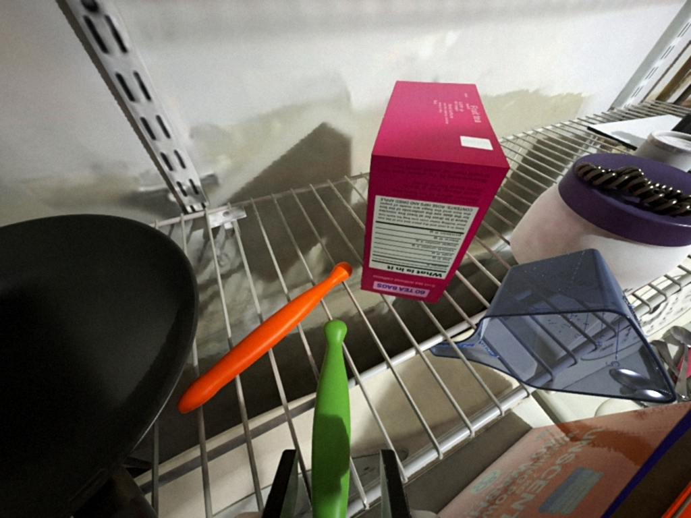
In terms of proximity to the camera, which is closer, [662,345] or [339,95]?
[339,95]

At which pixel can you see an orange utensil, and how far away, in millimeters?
(236, 365), 163 millimeters

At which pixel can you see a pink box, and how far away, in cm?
(455, 142), 13.3 cm

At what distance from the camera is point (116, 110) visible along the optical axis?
0.719ft

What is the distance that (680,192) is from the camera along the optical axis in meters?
0.15

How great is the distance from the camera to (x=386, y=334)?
1.03m

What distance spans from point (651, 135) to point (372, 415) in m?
0.40

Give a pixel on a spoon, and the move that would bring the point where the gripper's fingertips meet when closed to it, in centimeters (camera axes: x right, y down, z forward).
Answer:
(680, 390), offset (59.0, 12.9, 31.1)

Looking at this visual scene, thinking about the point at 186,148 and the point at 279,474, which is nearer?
the point at 279,474

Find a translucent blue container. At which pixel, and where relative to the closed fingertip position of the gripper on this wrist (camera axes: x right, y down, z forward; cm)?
(593, 325), offset (17.3, -5.5, 5.0)

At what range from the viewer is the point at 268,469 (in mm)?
249

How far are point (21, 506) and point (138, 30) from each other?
313 millimetres

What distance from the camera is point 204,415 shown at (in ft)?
2.57

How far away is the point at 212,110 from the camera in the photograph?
0.25m

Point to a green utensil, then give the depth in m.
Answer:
(330, 481), 0.126 m

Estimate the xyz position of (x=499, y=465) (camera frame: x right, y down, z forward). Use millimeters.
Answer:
(223, 300, 358)

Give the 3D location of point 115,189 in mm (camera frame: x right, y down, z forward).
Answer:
(-243, -74, 260)

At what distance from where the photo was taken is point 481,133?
0.462 feet

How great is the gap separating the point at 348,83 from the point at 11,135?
30.9cm

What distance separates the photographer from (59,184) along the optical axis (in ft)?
0.78

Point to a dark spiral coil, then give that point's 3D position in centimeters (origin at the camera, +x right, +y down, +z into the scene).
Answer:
(637,182), at (18.4, -4.8, 15.5)

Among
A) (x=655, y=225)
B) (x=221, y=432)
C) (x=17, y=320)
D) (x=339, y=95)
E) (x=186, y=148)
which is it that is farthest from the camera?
(x=221, y=432)

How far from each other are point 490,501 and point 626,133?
0.60m
